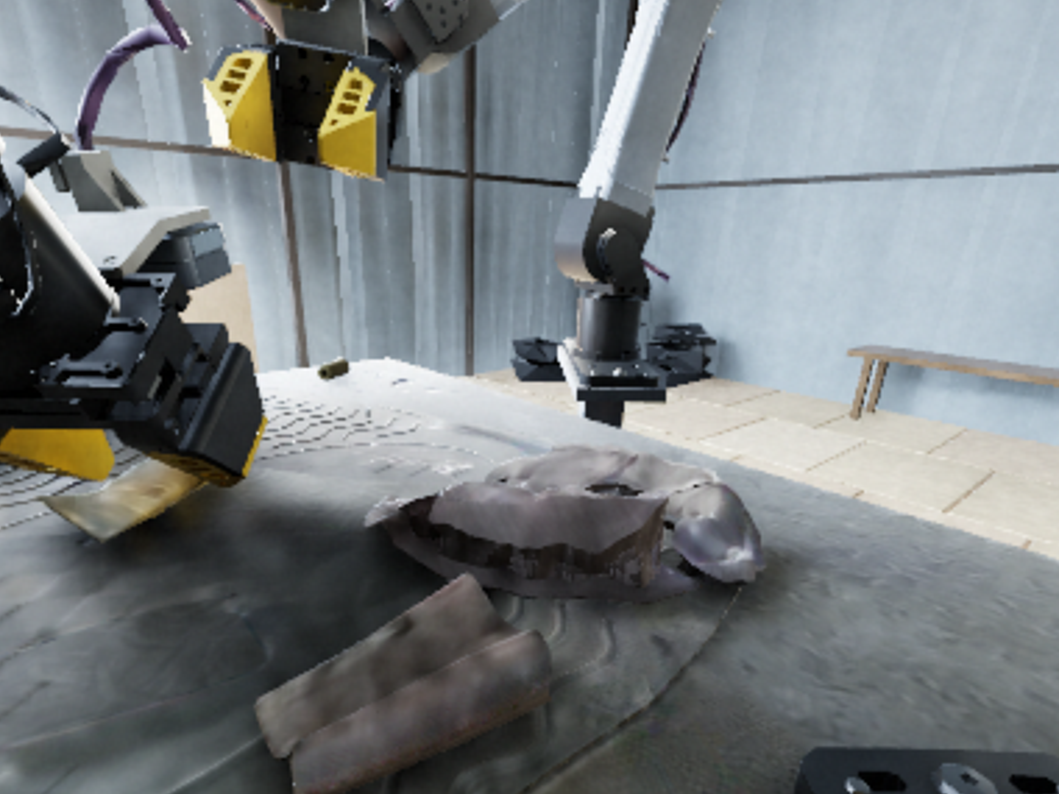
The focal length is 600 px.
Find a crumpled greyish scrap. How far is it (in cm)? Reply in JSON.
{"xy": [514, 522], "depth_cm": 22.6}
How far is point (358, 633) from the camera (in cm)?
20.5
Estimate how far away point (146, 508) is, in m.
0.26
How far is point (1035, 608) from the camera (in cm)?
23.1
